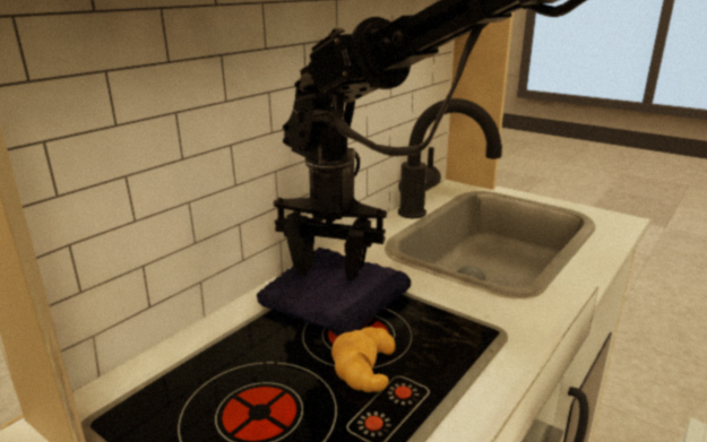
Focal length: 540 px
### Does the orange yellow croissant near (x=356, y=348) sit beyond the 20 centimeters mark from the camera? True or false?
True

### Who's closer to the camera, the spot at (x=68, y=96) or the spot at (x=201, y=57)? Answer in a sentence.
The spot at (x=68, y=96) is nearer.

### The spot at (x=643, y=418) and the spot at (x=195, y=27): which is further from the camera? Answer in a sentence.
The spot at (x=643, y=418) is the more distant one.

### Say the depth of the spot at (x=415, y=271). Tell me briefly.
Close to 55 centimeters.

